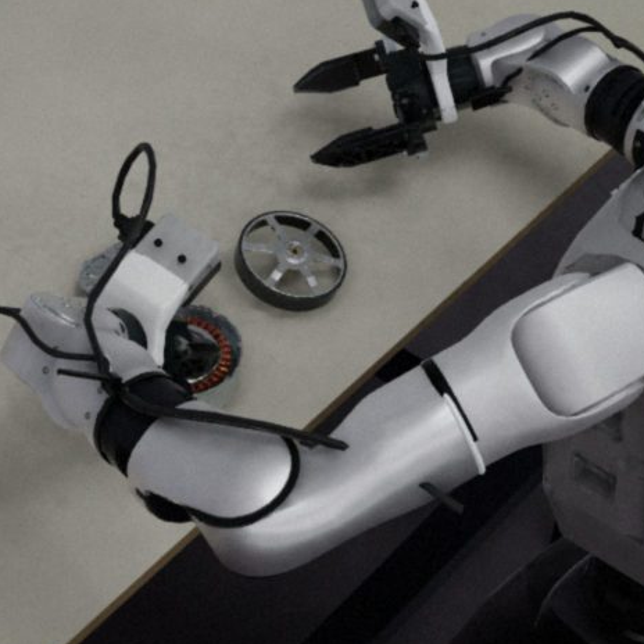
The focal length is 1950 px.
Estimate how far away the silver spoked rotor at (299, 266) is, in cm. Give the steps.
Physical span: about 8.4 cm
Edge pixels: (240, 236), (339, 286)
Span in the image = sqrt((339 - 240)^2 + (286 - 236)^2) = 111 px
Distance from the camera = focal length * physical span / span in the image = 1950 * 8.4 / 111 = 147.6 cm
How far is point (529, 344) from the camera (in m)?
1.040
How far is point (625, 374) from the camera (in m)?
1.039
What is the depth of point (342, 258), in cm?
148.7
